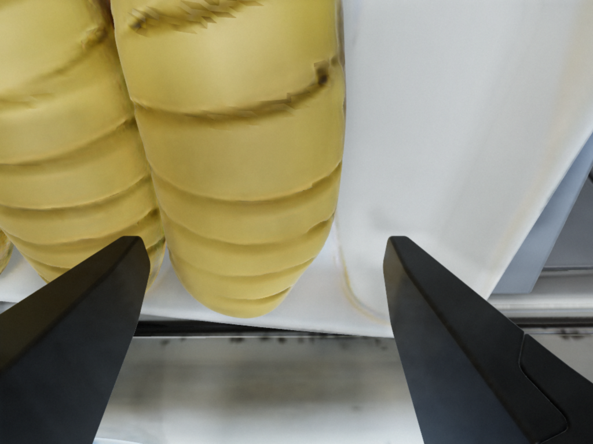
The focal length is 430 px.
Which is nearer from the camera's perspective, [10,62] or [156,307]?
[10,62]

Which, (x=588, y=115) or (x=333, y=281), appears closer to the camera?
(x=588, y=115)

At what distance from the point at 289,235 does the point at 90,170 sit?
0.049 metres

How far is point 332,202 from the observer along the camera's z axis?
112 millimetres

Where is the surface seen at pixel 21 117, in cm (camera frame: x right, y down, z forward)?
(-5.6, -2.1, 8.7)

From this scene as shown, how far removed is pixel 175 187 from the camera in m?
0.100

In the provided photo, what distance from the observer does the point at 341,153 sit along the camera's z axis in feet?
0.348

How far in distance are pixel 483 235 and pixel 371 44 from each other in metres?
0.070

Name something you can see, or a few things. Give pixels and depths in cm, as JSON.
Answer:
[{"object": "pastry", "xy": [216, 108], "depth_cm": 8.5}]

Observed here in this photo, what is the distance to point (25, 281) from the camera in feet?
0.524

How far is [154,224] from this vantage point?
0.124 metres

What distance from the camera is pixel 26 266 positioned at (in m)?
0.160

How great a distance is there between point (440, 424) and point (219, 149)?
2.55 inches

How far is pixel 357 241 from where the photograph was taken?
0.514ft

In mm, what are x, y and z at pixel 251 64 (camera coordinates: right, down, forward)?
(-8, -30, 81)

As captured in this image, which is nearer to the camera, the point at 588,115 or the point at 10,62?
the point at 10,62

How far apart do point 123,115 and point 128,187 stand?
0.018 m

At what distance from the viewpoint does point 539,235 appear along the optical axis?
15.7 centimetres
